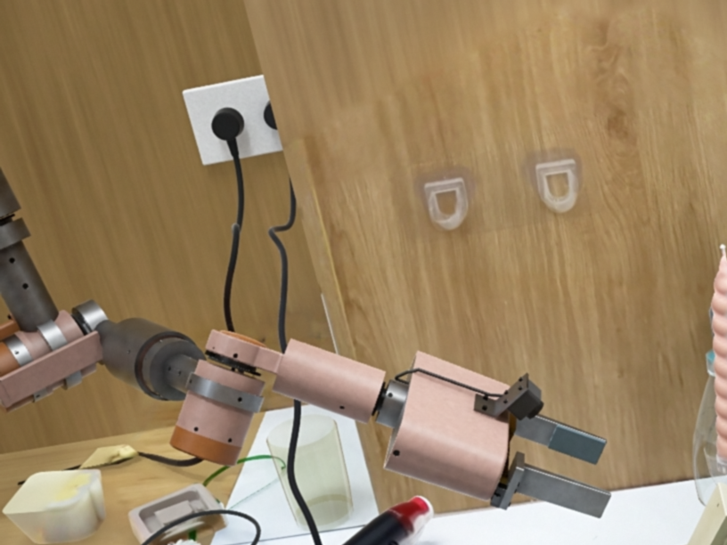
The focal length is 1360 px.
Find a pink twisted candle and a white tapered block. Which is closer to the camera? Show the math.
Pink twisted candle: pixel (722, 326), depth ≈ 108.6 cm
White tapered block: pixel (58, 502), depth ≈ 143.0 cm
Depths: 108.6 < 143.0
Closer: pink twisted candle
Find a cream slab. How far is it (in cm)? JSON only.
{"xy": [707, 542], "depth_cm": 105.1}
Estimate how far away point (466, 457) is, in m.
0.997
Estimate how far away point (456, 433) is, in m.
1.004
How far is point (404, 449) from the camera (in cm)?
99.3
